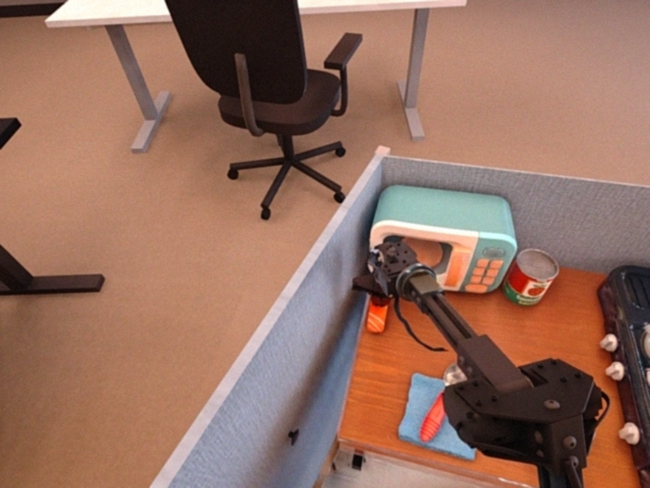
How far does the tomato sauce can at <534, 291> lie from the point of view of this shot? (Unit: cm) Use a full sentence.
Along the camera's viewing axis, the tomato sauce can at <534, 291> is 66.3 cm out.

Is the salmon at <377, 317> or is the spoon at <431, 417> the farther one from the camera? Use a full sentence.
Given the salmon at <377, 317> and the spoon at <431, 417>, the farther one from the lens is the salmon.

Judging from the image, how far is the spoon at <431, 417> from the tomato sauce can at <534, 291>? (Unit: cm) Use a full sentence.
The tomato sauce can at <534, 291> lies at a distance from the spoon at <431, 417> of about 28.0 cm.

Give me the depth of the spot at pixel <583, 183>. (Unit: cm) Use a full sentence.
The camera's distance to the spot at pixel <583, 183> comes out to 62.0 cm.

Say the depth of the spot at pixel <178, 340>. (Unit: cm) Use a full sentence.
In camera coordinates, the spot at pixel <178, 340> has a depth of 148.5 cm.

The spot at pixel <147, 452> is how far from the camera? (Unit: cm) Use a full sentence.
The camera's distance to the spot at pixel <147, 452> comes out to 123.6 cm.

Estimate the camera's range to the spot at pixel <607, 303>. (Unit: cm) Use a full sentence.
The estimated depth of the spot at pixel <607, 303> from the camera is 67.1 cm.

